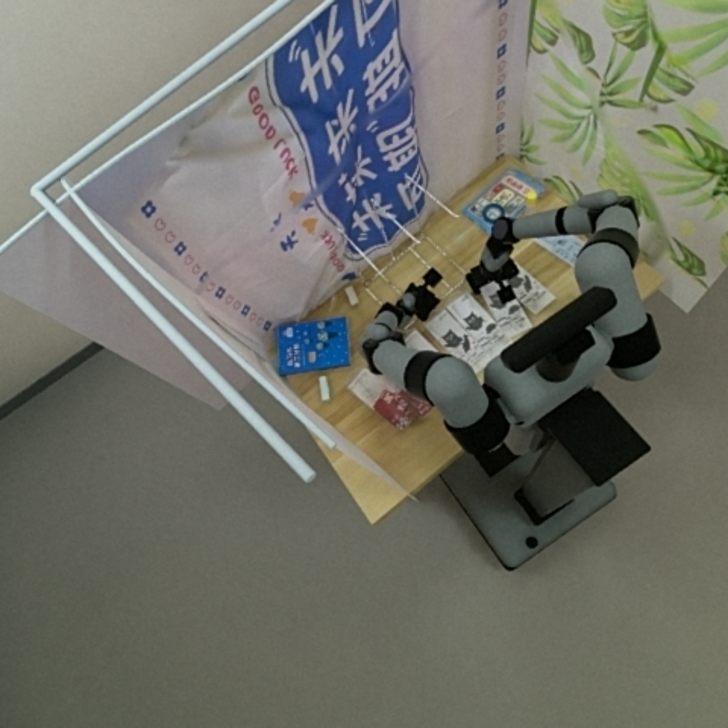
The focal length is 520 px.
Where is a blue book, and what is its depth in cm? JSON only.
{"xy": [308, 348], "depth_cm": 157.8}
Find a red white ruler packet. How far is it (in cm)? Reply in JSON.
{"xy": [363, 384], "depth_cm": 150.6}
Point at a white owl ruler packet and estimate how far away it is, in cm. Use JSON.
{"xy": [472, 317], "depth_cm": 150.1}
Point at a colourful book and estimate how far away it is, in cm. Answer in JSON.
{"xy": [498, 193], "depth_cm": 161.9}
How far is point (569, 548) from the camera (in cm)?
191.5
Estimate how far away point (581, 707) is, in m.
1.749
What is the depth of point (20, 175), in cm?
180.9
